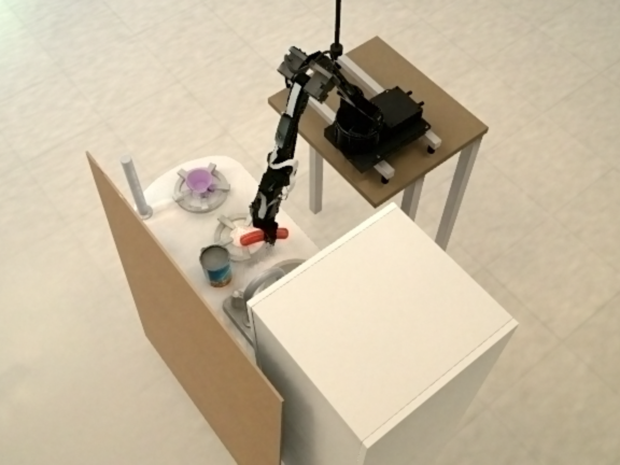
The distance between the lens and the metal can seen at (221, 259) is 1.47 m.
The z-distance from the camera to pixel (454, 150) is 1.60 m.
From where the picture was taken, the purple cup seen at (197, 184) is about 1.65 m away.
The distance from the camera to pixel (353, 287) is 1.10 m.
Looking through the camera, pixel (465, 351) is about 1.04 m away.
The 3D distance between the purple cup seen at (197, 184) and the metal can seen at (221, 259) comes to 0.26 m.
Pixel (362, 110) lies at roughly 1.39 m from the camera.
